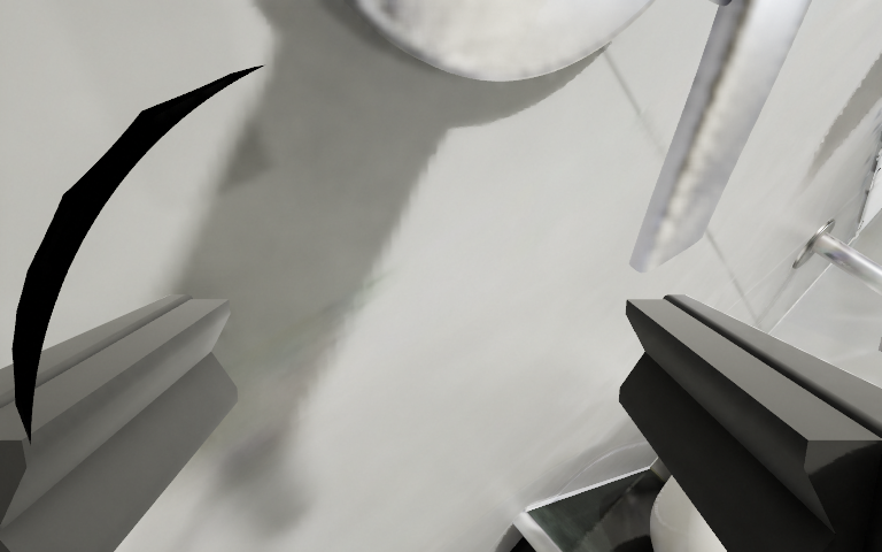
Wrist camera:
Tell me the along-axis distance from the gripper's tips to the shower lever.
Answer:
6 millimeters
Sideways, where's the surface at x=294, y=284 compared to the fingertips?
(1) right: 41 millimeters
(2) left: 41 millimeters
Answer:
2
Give me the side offset to the shower lever, measured from the fingertips.
(1) left: 56 millimeters
(2) right: 56 millimeters
Answer:
2
camera image wise should i go up or down to be aiming at the shower lever
(1) down
(2) up
Answer:
2
How far must I translate sideways so my jaws align with the surface at x=397, y=274?
Answer:
left: 12 millimeters
